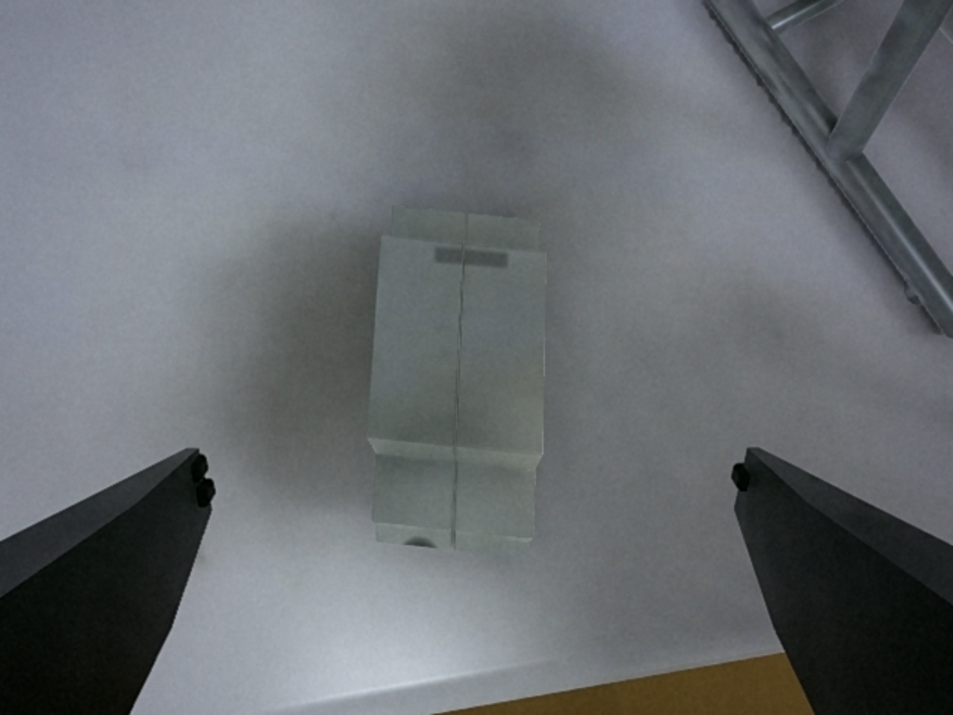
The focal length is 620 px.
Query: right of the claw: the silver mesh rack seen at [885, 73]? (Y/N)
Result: Y.
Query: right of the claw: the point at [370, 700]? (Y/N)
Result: N.
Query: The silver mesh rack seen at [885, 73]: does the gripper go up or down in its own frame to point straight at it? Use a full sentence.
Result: In the gripper frame, pointing straight at the silver mesh rack seen at [885, 73] requires the gripper to move up.
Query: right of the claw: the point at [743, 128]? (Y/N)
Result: Y.
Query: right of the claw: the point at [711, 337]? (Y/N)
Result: Y.
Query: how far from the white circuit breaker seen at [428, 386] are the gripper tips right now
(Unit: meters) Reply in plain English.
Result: Straight-line range from the fingertips to the white circuit breaker seen at [428, 386]: 0.035 meters.
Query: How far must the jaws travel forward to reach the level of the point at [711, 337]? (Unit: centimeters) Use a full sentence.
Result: The along-axis distance from the fingertips to the point at [711, 337] works out to 8.8 centimeters.
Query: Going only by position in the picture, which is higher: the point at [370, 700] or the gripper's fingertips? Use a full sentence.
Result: The gripper's fingertips are higher in the picture.
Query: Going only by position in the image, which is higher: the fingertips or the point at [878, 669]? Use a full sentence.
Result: In the image, the fingertips appear higher than the point at [878, 669].
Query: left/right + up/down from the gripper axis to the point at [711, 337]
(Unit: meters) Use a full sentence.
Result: The in-plane displacement from the gripper axis to the point at [711, 337] amounts to 0.065 meters right and 0.015 meters down.
